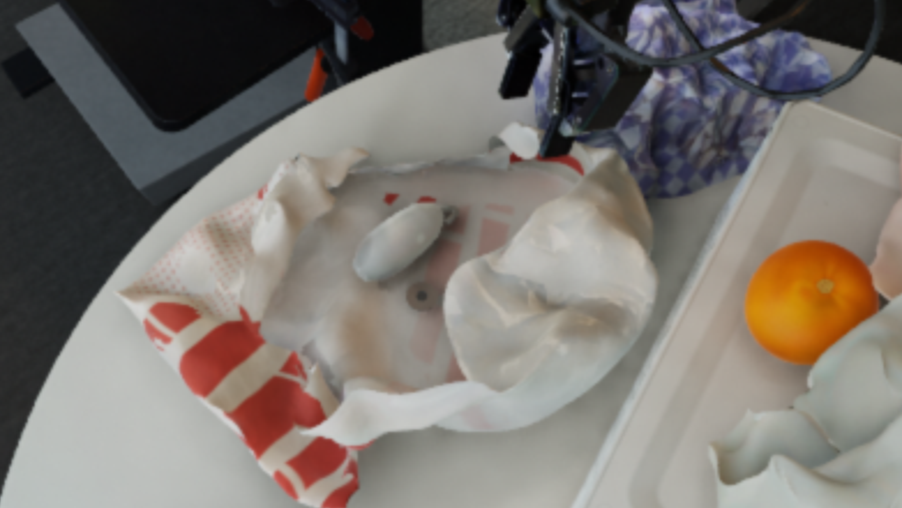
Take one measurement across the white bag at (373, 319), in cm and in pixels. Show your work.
True size ≈ 34.4 cm
Endpoints: (227, 424), (611, 150)
Apparent size = √((611 - 227)² + (424 - 150)²) = 472 px
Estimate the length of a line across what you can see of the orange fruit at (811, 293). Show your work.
True size ≈ 7.8 cm
Endpoints: (755, 339), (857, 256)
Apparent size = √((857 - 755)² + (339 - 256)²) = 132 px
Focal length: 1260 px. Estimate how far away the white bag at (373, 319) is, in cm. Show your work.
Depth = focal length · true size / apparent size = 1260 · 34.4 / 472 = 91.8 cm
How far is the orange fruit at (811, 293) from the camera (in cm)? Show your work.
Depth = focal length · true size / apparent size = 1260 · 7.8 / 132 = 74.5 cm
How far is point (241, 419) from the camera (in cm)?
91.0
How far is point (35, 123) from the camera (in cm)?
200.2
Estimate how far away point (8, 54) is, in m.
2.07
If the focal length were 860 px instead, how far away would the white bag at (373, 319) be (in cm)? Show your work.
Depth = focal length · true size / apparent size = 860 · 34.4 / 472 = 62.7 cm
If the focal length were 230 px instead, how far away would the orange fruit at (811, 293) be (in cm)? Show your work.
Depth = focal length · true size / apparent size = 230 · 7.8 / 132 = 13.6 cm
